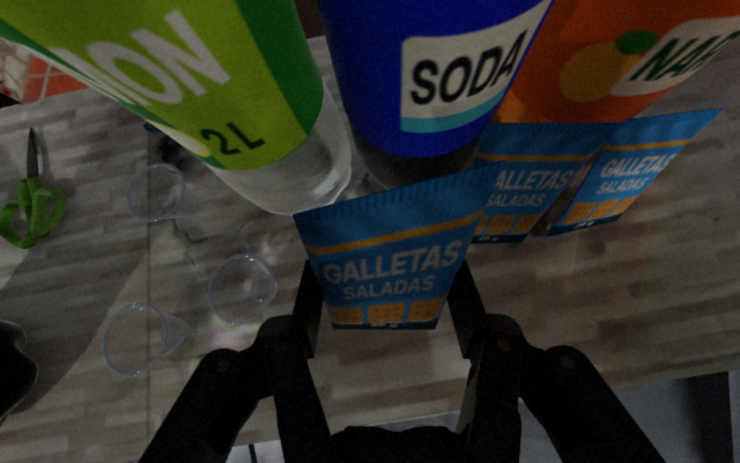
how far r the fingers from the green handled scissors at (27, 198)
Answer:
0.389 meters.
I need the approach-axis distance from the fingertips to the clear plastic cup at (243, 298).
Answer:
0.052 meters.
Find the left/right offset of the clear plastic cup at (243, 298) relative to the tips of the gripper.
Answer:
Left by 0.116 meters.
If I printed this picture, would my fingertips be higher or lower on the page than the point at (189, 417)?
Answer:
Higher.
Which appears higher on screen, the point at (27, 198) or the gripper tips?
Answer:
The point at (27, 198).
